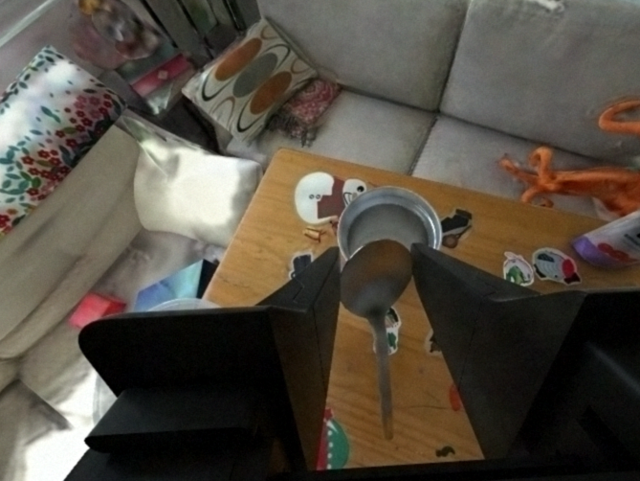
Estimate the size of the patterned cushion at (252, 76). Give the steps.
Physical size ≈ 48.5 cm
Edge pixels: (210, 116), (291, 40)
Size in the image = sqrt((291 - 210)^2 + (116 - 40)^2) = 111 px
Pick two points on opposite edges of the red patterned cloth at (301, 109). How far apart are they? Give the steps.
Physical size ≈ 38.2 cm
Edge pixels: (285, 136), (327, 69)
Size in the image = sqrt((327 - 285)^2 + (136 - 69)^2) = 79 px
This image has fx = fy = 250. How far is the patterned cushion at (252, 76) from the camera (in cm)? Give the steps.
Distance = focal length * physical size / size in the image = 250 * 48.5 / 111 = 109.2 cm
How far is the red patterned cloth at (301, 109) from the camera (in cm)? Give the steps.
Distance = focal length * physical size / size in the image = 250 * 38.2 / 79 = 120.9 cm
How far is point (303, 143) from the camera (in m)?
1.09
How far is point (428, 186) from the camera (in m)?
0.39
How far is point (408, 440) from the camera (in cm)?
27.9
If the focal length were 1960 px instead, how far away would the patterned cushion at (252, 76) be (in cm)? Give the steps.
Distance = focal length * physical size / size in the image = 1960 * 48.5 / 111 = 856.4 cm
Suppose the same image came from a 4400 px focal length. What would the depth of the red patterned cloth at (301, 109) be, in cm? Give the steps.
Distance = focal length * physical size / size in the image = 4400 * 38.2 / 79 = 2127.6 cm
